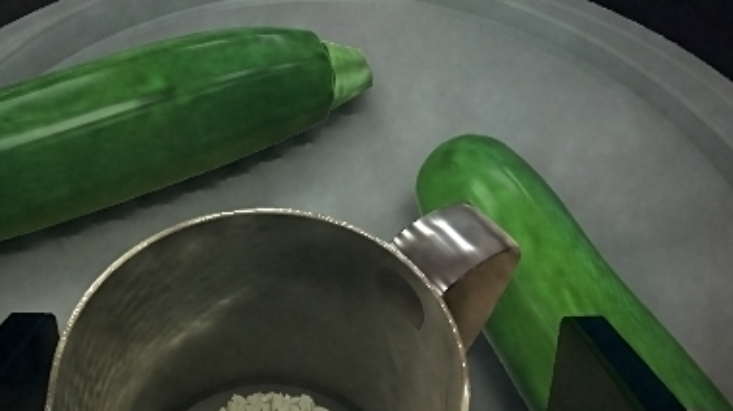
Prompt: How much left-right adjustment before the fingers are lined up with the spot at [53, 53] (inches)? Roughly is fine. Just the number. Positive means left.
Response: 4

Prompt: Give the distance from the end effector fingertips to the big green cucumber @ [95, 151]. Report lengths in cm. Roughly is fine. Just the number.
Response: 11

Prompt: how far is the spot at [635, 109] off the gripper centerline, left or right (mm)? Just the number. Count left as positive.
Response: -130

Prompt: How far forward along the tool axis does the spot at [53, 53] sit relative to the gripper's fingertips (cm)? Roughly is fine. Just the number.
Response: 17

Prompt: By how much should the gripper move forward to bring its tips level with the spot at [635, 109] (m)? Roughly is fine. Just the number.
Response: 0.16

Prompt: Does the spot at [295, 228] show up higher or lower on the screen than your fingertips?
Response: higher

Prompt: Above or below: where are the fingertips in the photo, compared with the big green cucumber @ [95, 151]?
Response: below

